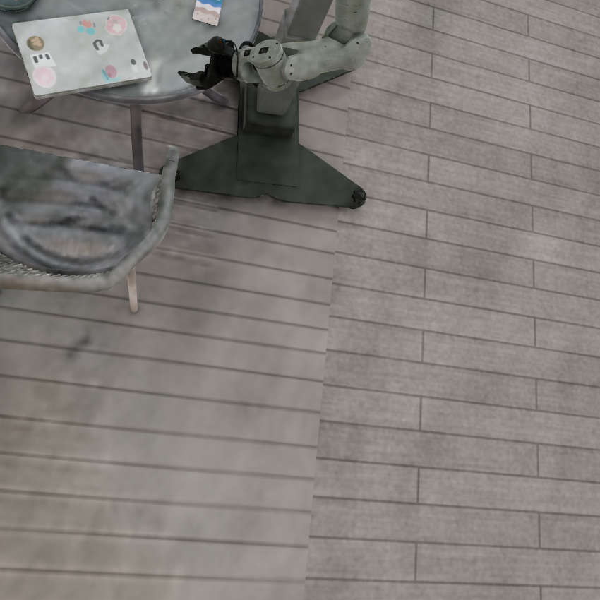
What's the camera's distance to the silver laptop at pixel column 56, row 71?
Approximately 1.6 m.

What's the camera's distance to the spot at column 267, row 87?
Approximately 1.4 m.

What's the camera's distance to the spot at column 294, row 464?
Approximately 2.3 m.

